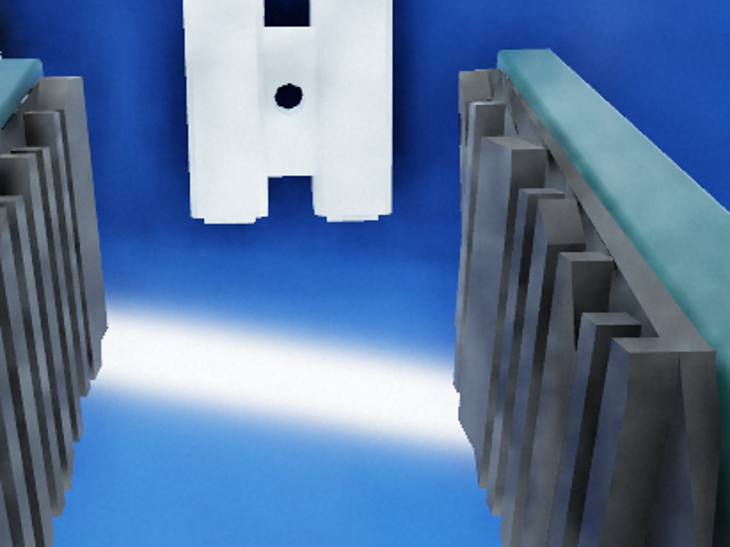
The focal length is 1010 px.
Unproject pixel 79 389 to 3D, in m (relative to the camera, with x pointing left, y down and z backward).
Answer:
(0.022, 0.009, -0.076)

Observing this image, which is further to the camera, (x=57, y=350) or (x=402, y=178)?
(x=402, y=178)

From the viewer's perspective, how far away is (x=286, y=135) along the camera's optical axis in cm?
8.6

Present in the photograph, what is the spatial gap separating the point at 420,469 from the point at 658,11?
0.049m

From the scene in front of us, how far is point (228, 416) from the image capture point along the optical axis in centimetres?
9.9

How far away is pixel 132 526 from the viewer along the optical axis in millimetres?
101

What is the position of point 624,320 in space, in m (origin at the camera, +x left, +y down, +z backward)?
(-0.011, 0.002, -0.046)

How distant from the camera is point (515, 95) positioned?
72mm

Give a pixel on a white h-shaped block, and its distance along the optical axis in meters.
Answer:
(329, 75), 0.085 meters

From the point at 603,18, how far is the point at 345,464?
0.160 ft

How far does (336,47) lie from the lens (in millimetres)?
84

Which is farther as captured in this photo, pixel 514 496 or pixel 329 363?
pixel 329 363

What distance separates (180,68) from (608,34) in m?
0.039

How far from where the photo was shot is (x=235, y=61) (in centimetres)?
8.4

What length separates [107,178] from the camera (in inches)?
3.66

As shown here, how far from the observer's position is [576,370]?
49mm

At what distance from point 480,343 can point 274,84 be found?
0.098 feet
